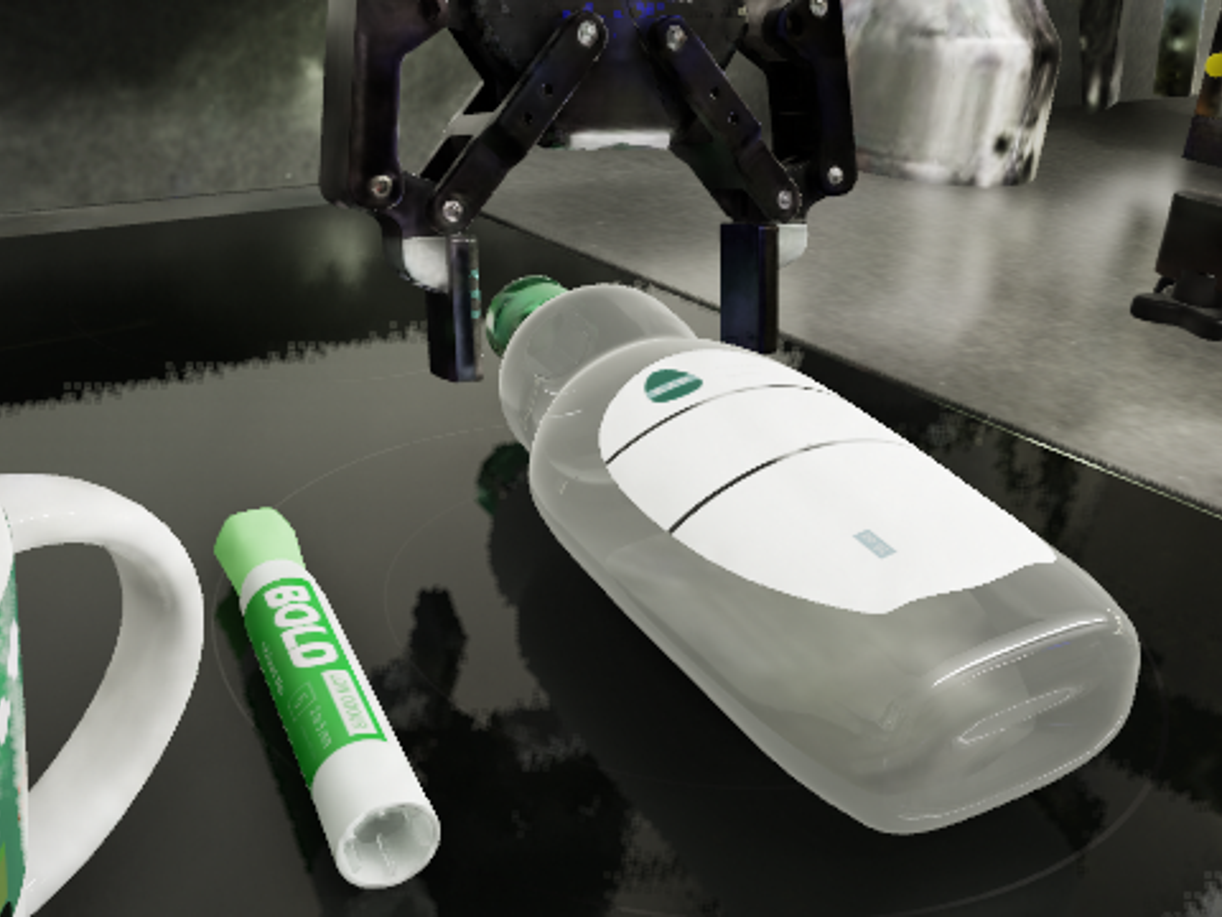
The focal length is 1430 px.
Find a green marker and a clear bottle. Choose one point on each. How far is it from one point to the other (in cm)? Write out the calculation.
Green marker: pixel (329, 699), depth ≈ 27.1 cm
Clear bottle: pixel (660, 452), depth ≈ 33.1 cm
Offset across the image ≈ 7.8 cm
Depth offset = 33.1 - 27.1 = 6.0 cm
Total distance = √(offset across the image² + depth offset²) = √(7.8² + 6.0²) = 9.8 cm
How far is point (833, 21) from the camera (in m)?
0.408
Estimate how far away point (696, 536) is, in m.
0.306
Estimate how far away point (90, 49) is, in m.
0.607
